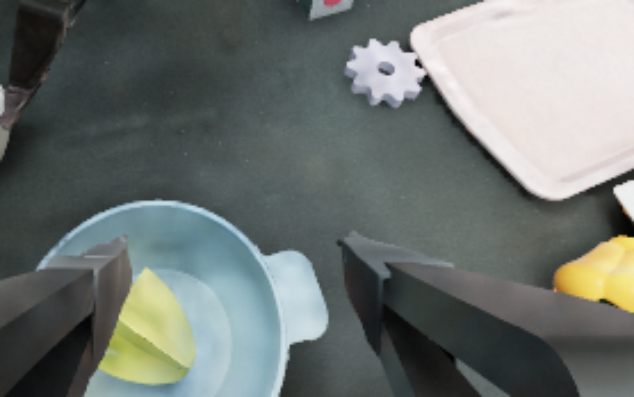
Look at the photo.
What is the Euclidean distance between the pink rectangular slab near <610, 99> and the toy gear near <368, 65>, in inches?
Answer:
approx 6.7in
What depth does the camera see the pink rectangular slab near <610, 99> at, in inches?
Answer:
14.7in.
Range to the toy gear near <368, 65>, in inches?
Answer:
It's 13.2in away.
